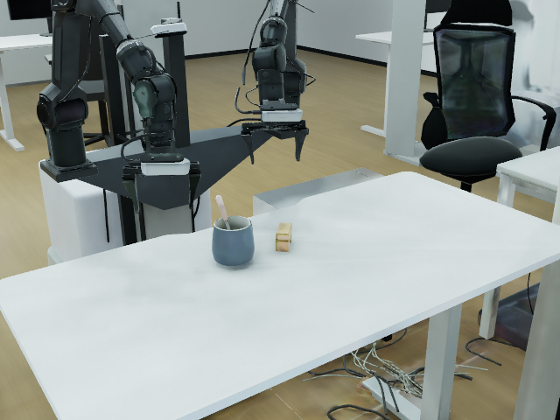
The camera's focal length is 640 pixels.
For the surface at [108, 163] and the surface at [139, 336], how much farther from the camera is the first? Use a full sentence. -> Depth-wise, the surface at [108, 163] exceeds the surface at [139, 336] by 0.45 metres.
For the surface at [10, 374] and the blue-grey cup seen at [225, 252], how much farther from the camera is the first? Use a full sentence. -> Depth-wise, the surface at [10, 374] exceeds the blue-grey cup seen at [225, 252] by 0.89 metres.
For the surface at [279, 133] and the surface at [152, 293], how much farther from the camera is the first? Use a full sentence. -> Depth-wise, the surface at [279, 133] exceeds the surface at [152, 293] by 0.47 metres.
